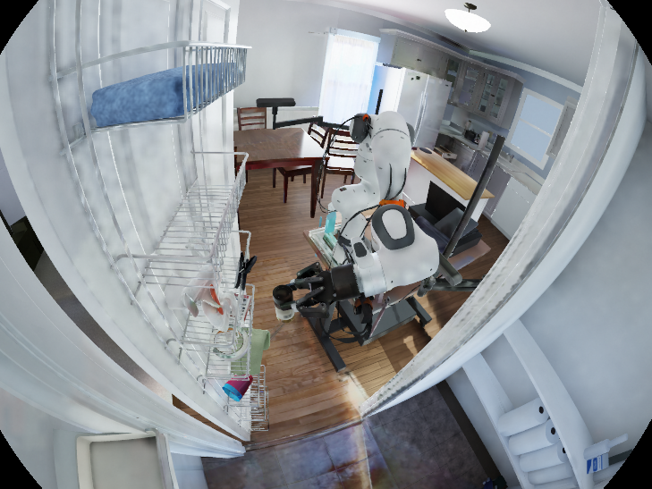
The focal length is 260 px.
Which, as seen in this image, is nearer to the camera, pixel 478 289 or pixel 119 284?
pixel 119 284

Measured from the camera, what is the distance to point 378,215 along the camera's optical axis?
53.0 cm

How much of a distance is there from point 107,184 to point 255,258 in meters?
0.306

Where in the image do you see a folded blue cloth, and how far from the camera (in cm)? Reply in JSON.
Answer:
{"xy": [160, 101], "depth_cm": 14.7}

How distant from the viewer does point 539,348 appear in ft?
3.011

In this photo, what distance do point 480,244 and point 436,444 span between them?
142.4 centimetres

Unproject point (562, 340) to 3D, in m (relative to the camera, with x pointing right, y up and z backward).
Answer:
(1.125, -0.458, -0.798)

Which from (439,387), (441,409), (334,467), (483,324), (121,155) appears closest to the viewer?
(121,155)

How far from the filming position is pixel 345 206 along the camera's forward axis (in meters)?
0.976

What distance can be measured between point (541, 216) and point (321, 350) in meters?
1.634

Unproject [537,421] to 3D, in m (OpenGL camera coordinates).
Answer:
(1.008, -0.841, -0.714)

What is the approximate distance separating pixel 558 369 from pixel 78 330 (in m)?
1.651

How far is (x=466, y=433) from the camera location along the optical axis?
128.0 cm

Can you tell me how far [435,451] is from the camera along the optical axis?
1.199 m

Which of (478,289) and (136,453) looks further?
(478,289)

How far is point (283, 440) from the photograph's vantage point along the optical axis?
48.04 inches

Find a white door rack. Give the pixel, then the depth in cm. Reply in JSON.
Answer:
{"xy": [113, 178], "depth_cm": 20.7}

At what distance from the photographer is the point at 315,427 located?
131.1 centimetres

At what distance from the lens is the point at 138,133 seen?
0.248 m
